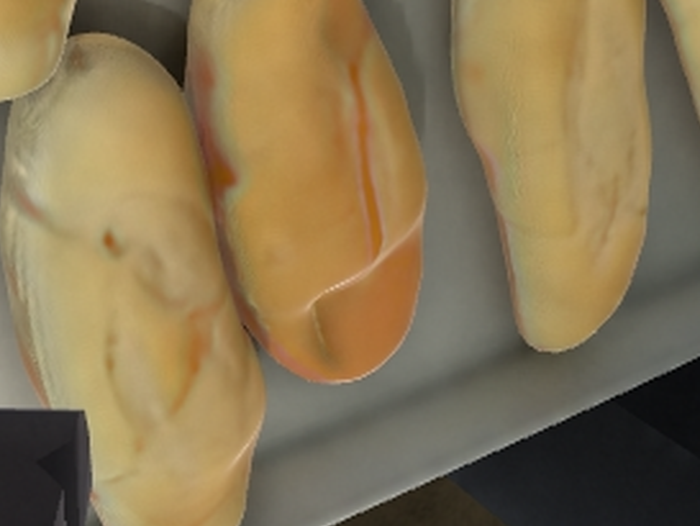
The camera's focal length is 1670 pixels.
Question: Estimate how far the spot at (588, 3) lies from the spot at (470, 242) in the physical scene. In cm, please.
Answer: It's about 8.8 cm.

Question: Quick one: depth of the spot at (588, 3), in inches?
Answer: Roughly 17.9 in from the viewpoint.

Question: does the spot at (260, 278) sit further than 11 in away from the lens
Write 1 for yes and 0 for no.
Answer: 1

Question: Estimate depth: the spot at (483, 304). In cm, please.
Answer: It's 52.1 cm away.

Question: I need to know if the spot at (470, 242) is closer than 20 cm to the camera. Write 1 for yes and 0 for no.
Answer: 0

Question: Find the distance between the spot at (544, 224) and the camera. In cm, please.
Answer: Around 48.7 cm.

